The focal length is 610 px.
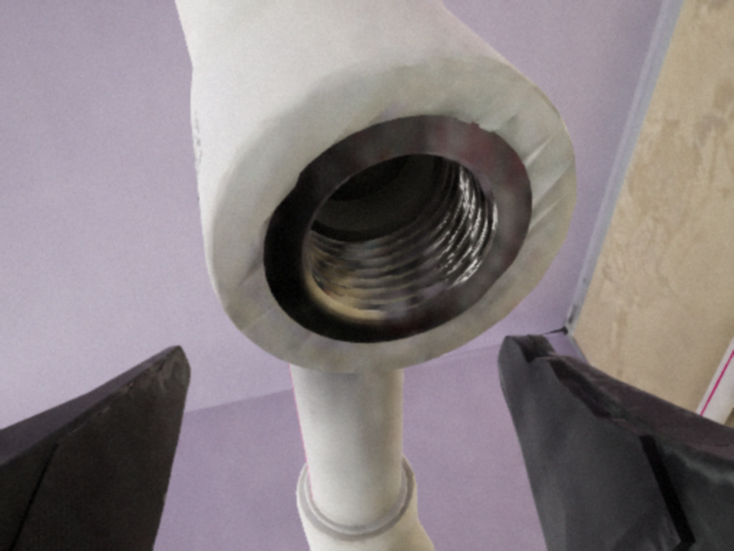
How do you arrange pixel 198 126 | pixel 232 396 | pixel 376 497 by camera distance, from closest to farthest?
pixel 198 126, pixel 376 497, pixel 232 396

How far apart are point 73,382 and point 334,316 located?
0.797 m

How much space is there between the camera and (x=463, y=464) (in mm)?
786

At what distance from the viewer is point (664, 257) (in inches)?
24.83

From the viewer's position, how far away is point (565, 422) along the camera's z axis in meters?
0.114

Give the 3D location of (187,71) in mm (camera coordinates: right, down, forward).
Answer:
(-155, -176, 525)

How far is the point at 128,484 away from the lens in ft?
0.386

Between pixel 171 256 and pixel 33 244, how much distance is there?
13.2 centimetres

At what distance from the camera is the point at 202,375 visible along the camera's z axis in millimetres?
809

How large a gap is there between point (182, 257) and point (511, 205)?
25.26 inches

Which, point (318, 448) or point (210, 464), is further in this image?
point (210, 464)

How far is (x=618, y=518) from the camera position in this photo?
0.094 meters

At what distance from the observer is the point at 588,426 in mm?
103

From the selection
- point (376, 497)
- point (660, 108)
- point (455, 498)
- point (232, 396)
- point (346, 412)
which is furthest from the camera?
point (232, 396)

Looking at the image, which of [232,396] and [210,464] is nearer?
[210,464]

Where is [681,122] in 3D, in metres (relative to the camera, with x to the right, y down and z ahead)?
(0.294, -0.143, 0.568)

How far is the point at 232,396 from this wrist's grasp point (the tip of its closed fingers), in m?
0.749

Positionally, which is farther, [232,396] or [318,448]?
[232,396]

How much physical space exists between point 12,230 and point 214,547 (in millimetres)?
425

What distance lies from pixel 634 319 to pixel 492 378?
234 millimetres

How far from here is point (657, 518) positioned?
0.271 feet

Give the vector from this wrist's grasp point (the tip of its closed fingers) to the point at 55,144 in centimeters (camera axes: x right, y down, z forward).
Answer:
(-27.5, -13.1, 39.5)

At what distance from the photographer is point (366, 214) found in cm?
7.8

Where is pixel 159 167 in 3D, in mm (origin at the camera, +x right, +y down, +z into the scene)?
(-199, -104, 582)

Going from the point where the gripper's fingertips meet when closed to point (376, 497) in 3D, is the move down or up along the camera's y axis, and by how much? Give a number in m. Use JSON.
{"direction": "down", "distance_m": 0.042}

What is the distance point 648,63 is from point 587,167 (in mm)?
130

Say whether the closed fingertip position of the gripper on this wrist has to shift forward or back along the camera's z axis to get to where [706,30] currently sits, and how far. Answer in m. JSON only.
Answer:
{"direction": "forward", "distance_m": 0.370}
